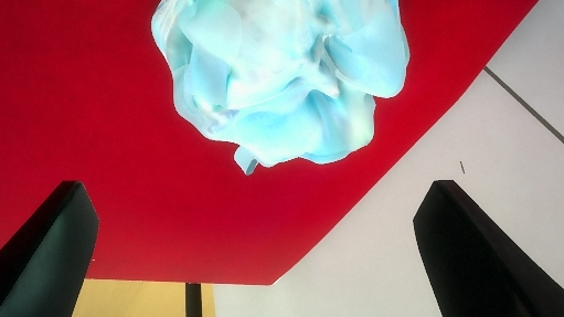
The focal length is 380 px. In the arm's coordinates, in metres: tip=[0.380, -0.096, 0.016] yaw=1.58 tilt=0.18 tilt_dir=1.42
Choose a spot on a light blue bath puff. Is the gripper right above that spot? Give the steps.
Light blue bath puff: at (318, 60)
Where the gripper would land: (225, 62)
Gap right in the picture ≈ 0.042 m
Gap up in the picture ≈ -0.001 m
Picture right, in the arm's axes = (cos(yaw), sin(yaw)) = (cos(1.58), sin(1.58)) = (-0.009, 1.000)
Picture up, in the arm's axes = (-sin(yaw), cos(yaw)) = (-1.000, -0.009)
Move = gap right × picture right + gap up × picture up = 0.042 × (-0.009, 1.000) + (-0.001) × (-1.000, -0.009) = (0.001, 0.042) m
Target = tip + move = (0.380, -0.096) + (0.001, 0.042) = (0.381, -0.054) m
Distance to move = √(0.001² + 0.042²) = 0.042 m
Lined up (within 0.02 m)? 0.042 ≥ 0.02, so no
